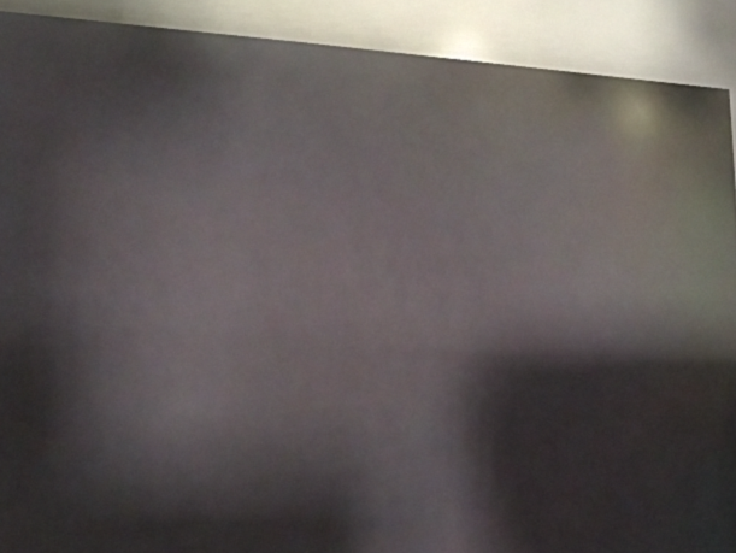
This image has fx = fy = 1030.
the dark grey rectangular block near (87,292) observed depth = 9.5 centimeters
the point at (469,71) depth from viewpoint = 10.5 centimeters
the point at (255,70) distance from lens = 10.1 centimeters
spatial distance the point at (343,307) to the dark grey rectangular block near (87,292) = 2.4 centimeters
the point at (294,198) ↔ the point at (435,209) distance = 1.4 centimeters
